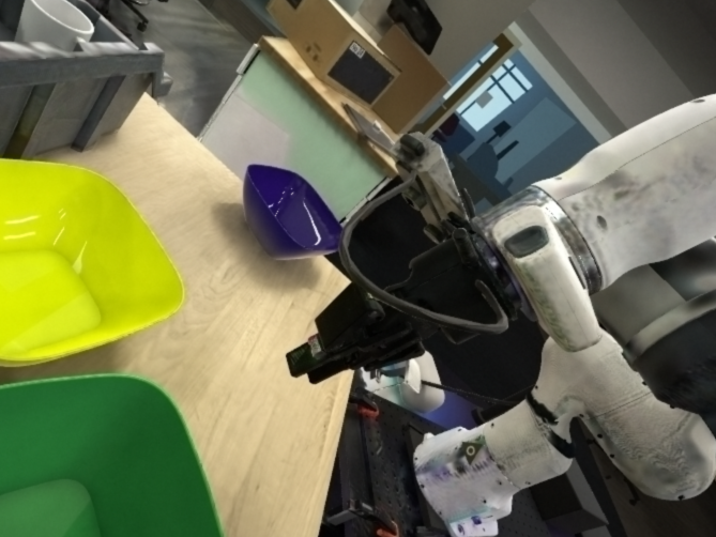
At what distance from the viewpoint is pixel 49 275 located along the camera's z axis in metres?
0.386

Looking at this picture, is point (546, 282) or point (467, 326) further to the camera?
point (546, 282)

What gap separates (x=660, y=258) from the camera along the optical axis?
0.289 m

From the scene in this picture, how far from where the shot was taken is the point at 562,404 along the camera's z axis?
2.109 feet

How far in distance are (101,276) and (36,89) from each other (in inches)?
7.62

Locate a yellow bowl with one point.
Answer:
(73, 255)

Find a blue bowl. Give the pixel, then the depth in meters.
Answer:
[292,202], 0.822 meters

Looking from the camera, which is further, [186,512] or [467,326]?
[186,512]

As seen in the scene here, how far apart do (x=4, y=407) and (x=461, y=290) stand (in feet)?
1.017

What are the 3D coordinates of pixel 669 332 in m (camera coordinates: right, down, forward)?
(0.204, 0.043, 0.300)

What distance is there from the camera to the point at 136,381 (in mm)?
295

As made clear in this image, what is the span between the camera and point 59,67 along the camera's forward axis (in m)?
0.352

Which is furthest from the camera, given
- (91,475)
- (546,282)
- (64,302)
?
(64,302)

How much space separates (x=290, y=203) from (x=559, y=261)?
0.649m

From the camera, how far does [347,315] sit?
29.0 centimetres

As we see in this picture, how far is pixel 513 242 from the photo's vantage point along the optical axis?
0.266 m

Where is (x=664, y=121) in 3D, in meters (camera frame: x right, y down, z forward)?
(0.187, -0.091, 0.282)

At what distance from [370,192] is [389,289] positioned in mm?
1706

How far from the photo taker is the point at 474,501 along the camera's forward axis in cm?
69.7
